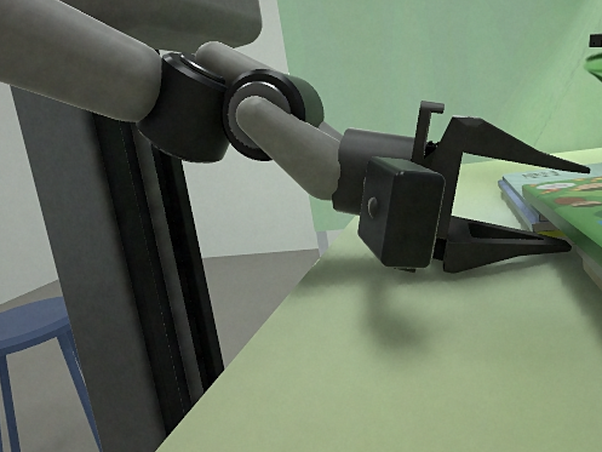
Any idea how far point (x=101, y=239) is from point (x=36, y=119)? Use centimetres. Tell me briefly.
It comes to 13.3 centimeters.
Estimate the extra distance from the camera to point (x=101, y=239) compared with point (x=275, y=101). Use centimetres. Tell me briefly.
17.4 centimeters, approximately.
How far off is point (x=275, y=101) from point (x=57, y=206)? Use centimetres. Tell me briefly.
That's roughly 30.1 centimeters.
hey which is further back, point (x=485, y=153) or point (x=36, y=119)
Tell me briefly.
It would be point (x=36, y=119).
